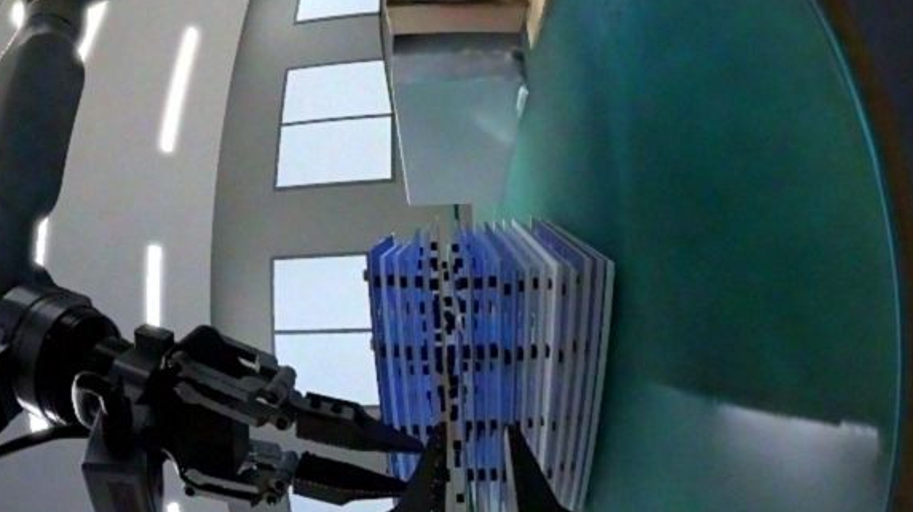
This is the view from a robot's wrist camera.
Q1. left/right distance from the fingertips to the spot at <551, 262>
Tell me briefly.
A1. Just about 39 mm right.

Q2. Fingertips to the circuit board panel located at <455, 415>: how far? Tell me briefly.
A2. The circuit board panel located at <455, 415> is 145 mm away.

Q3. Am I, at my fingertips, closer than 540 mm to the fume extractor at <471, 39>? True or false?
A3. True

Q4. Are you pointing at the spot at <302, 434> closely enough that the miss is under 40 mm? True or false?
A4. False

